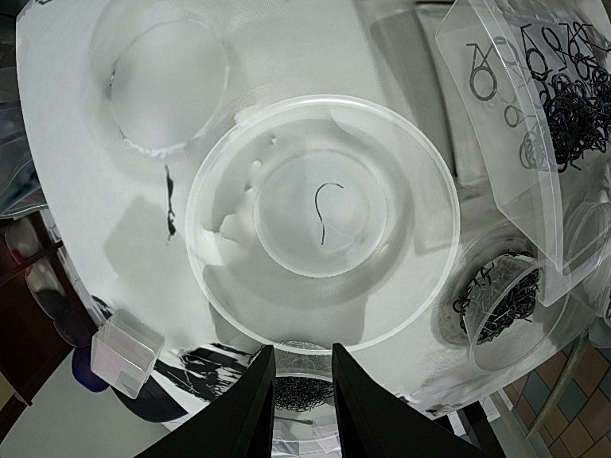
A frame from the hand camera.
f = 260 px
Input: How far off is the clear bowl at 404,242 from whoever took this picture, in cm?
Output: Maybe 13.4 centimetres.
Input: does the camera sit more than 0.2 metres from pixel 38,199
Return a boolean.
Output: true
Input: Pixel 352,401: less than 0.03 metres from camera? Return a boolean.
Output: false
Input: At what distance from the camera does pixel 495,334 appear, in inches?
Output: Maybe 6.6 inches.
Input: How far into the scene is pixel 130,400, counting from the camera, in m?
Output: Its depth is about 0.799 metres.
